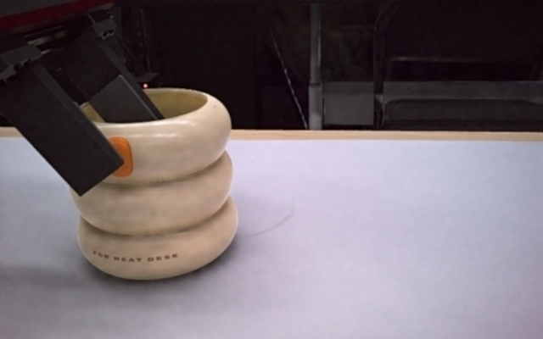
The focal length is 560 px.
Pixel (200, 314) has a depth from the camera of 30 cm.
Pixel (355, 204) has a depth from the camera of 42 cm.
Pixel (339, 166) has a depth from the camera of 50 cm.
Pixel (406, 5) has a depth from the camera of 99 cm.
